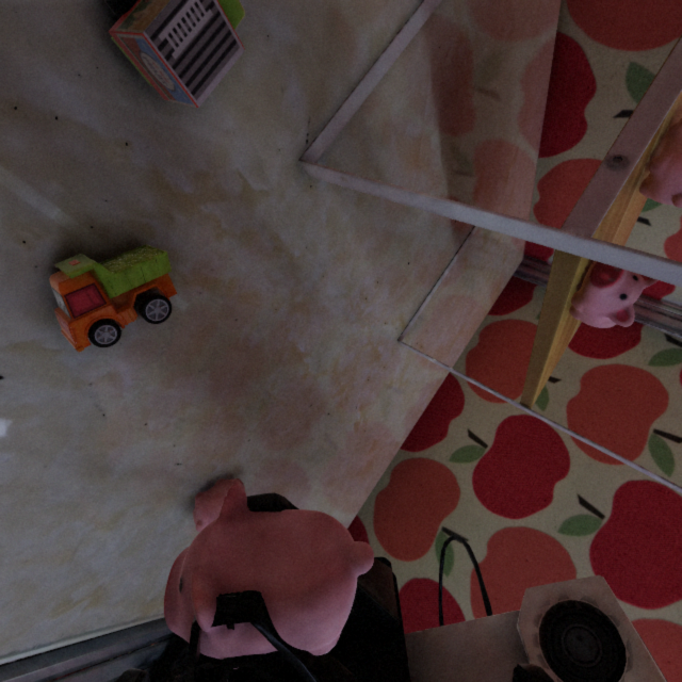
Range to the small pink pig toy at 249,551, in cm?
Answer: 9.1 cm
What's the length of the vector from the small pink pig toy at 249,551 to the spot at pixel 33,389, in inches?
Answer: 5.8 in
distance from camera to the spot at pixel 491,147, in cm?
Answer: 44.1 cm
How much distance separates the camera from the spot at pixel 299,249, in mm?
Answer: 273 mm
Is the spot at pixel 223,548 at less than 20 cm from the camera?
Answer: yes
